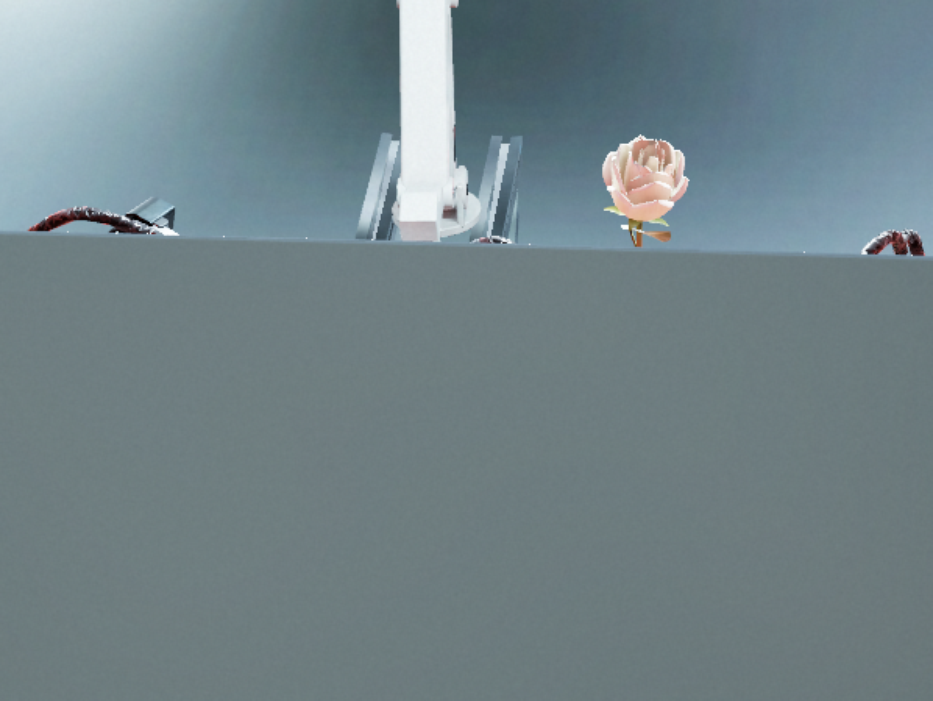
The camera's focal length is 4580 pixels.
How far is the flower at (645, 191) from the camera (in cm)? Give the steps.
Real span ≈ 6.6 cm
Endpoints: (643, 137), (647, 235)
Apparent span = sqrt((647 - 643)^2 + (235 - 137)^2) = 98 px
Depth = focal length * real span / apparent span = 4580 * 6.6 / 98 = 308.4 cm
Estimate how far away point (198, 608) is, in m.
2.536
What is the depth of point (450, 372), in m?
2.434
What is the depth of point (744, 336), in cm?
239.8
